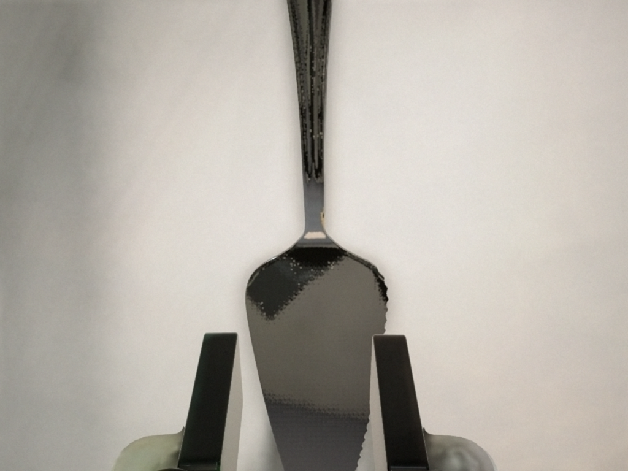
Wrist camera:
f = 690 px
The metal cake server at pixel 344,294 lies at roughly 22.7 centimetres from the camera.
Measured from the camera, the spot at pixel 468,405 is 25.8 centimetres away.
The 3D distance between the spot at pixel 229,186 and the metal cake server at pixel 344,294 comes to 5.2 centimetres.
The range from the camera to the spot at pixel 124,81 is 19.8 centimetres.
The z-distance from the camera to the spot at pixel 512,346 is 24.5 centimetres.
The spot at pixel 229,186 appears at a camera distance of 21.4 centimetres.
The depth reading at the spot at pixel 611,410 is 25.9 centimetres.
